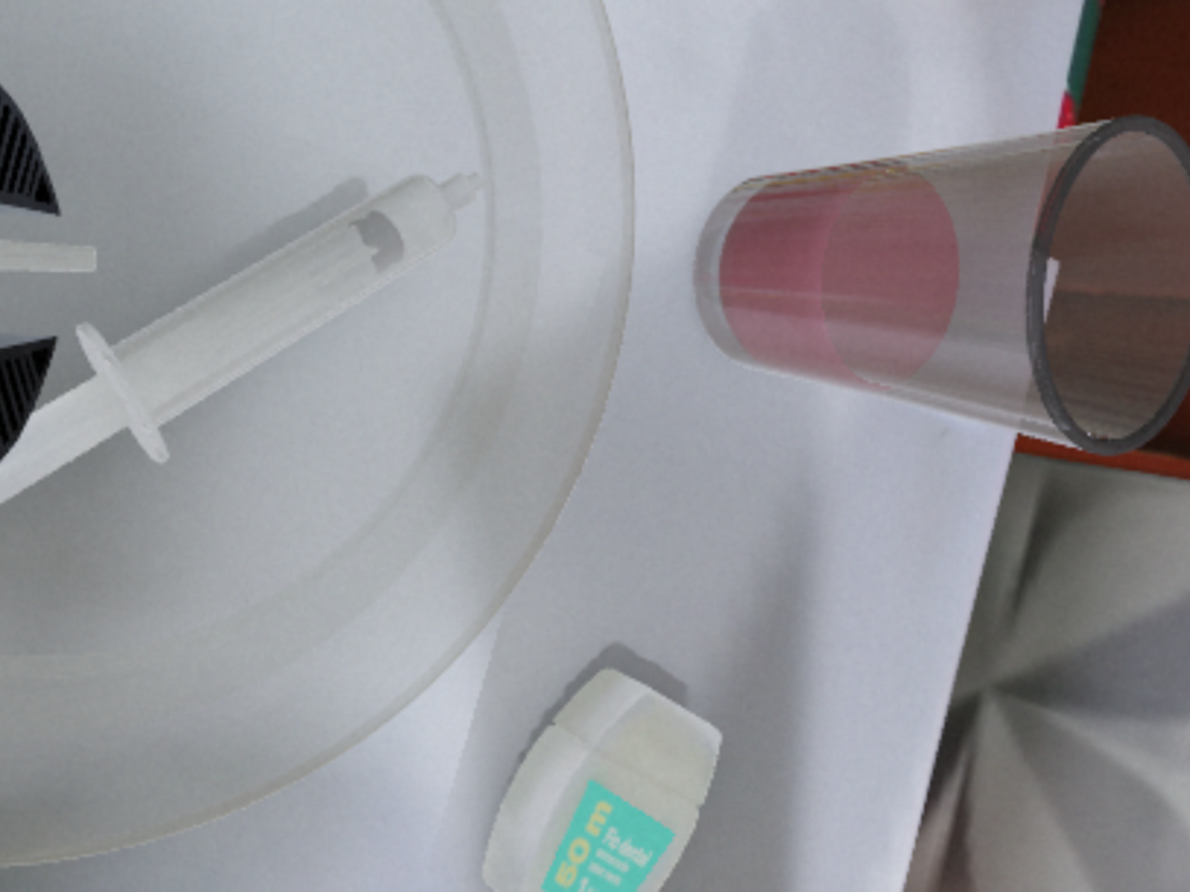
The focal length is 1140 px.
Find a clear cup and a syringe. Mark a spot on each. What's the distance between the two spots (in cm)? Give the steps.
Clear cup: at (878, 276), depth: about 24.4 cm
Syringe: at (159, 361), depth: about 20.3 cm
Offset across the image: about 14.5 cm
Depth offset = 24.4 - 20.3 = 4.1 cm
Distance = sqrt(offset across the image^2 + depth offset^2) = sqrt(14.5^2 + 4.1^2) = 15.1 cm
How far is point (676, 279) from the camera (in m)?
0.299
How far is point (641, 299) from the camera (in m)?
0.293
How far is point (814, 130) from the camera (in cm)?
32.1
